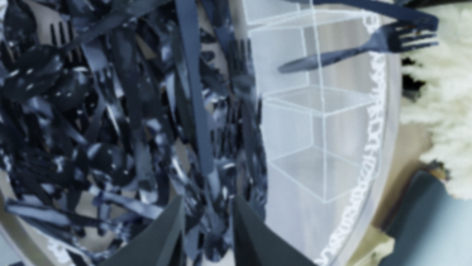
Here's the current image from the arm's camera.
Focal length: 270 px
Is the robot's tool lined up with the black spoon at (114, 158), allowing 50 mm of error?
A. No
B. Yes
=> A
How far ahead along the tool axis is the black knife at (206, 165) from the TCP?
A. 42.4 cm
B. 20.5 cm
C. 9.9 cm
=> C
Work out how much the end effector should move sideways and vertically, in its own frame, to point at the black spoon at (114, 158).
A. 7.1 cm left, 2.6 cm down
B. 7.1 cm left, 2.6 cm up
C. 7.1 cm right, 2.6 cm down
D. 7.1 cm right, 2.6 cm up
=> A
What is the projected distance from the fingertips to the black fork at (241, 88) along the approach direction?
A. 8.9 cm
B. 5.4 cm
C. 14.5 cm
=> C
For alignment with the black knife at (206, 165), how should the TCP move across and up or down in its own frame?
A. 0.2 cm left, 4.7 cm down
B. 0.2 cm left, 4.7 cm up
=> A
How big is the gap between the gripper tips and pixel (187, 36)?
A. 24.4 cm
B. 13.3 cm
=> B
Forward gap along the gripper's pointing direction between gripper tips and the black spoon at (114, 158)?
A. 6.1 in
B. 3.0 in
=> B
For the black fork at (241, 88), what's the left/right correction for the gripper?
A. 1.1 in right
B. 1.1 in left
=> A
